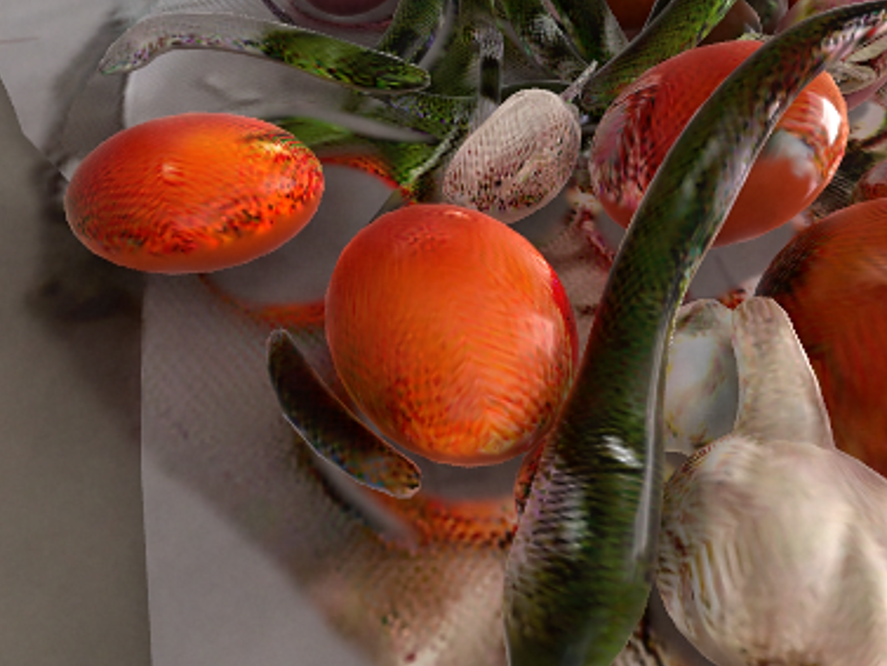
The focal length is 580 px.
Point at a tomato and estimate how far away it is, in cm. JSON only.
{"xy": [429, 309], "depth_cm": 8.1}
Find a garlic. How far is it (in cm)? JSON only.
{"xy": [819, 568], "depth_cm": 6.7}
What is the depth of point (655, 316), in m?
0.085
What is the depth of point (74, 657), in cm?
8.7
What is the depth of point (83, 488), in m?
0.101
